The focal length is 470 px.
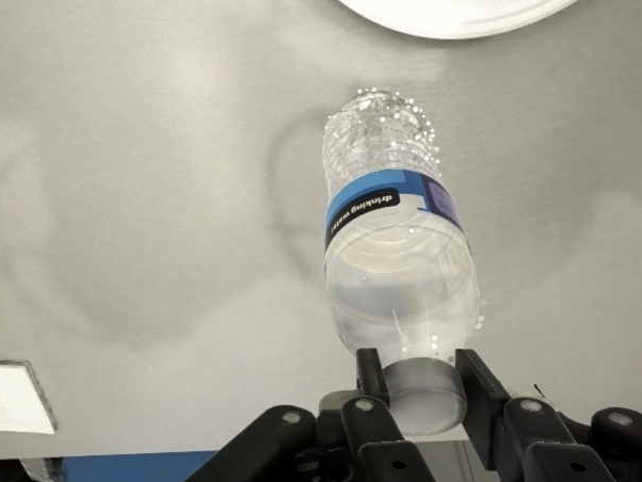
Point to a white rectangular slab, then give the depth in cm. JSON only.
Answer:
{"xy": [13, 407], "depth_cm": 53.4}

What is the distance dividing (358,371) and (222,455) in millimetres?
59

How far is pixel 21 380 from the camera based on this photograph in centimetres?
50.1

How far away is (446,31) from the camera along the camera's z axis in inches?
10.21

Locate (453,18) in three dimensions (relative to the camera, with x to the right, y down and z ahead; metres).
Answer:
(0.073, -0.123, 0.259)

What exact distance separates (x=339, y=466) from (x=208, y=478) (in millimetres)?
35

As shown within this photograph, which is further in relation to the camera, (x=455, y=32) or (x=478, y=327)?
(x=455, y=32)

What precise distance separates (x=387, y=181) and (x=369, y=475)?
133 millimetres

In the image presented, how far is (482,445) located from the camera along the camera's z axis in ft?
0.44

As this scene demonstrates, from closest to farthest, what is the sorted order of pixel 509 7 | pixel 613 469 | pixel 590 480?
1. pixel 590 480
2. pixel 613 469
3. pixel 509 7

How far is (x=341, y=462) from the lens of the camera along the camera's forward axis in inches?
4.44

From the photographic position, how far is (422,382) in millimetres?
143

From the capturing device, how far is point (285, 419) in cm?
11.2

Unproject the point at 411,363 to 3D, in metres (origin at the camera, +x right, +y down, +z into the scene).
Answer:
(0.029, 0.039, 0.149)

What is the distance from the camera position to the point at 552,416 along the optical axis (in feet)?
0.37

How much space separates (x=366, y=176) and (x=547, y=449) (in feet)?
0.45

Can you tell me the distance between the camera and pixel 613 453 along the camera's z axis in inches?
4.28

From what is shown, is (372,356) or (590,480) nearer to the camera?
(590,480)

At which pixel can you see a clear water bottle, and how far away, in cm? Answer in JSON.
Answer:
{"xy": [369, 260], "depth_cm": 17.0}
